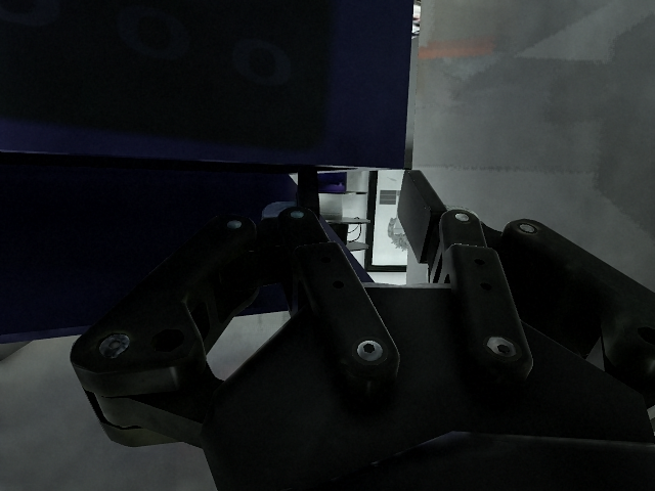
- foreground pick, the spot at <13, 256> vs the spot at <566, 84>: spot at <13, 256>
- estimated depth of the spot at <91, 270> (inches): 5.5
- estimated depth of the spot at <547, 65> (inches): 7.1
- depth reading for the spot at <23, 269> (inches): 5.3
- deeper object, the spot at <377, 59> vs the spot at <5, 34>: spot at <377, 59>
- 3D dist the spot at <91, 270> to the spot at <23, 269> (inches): 0.8
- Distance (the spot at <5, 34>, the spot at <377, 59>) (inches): 4.0
